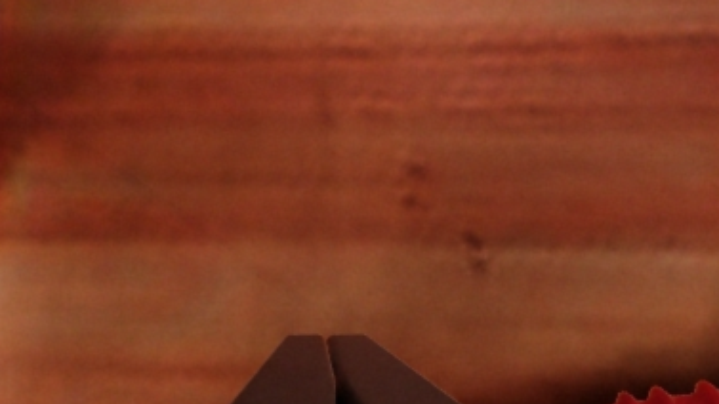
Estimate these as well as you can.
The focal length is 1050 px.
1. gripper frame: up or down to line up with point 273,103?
Up
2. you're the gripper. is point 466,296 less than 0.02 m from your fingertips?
No
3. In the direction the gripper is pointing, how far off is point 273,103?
Approx. 4.6 cm
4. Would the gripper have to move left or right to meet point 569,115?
Right
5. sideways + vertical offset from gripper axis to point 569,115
Right: 3.6 cm, then up: 1.8 cm
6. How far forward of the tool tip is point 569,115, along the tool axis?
Approx. 3.8 cm
